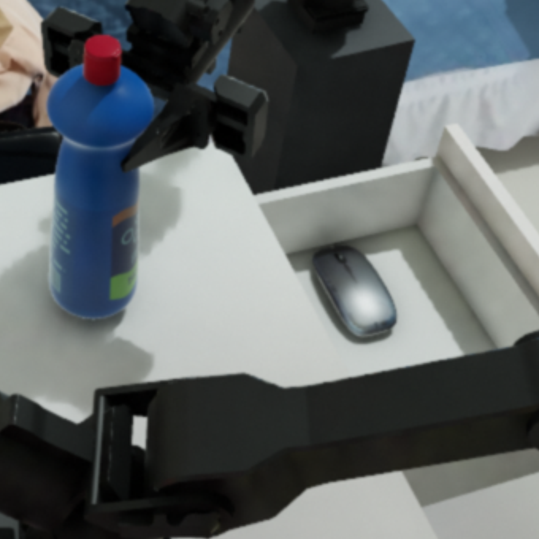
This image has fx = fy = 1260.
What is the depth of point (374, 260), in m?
1.28
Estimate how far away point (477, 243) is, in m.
1.21
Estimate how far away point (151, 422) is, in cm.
66.7
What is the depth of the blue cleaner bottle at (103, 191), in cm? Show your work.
True size ≈ 6.4 cm
Opposite edges: (54, 191), (139, 191)
Size in the image = 139 - 54 = 85 px
Distance = focal length * true size / size in the image = 1260 * 6.4 / 85 = 94.9 cm
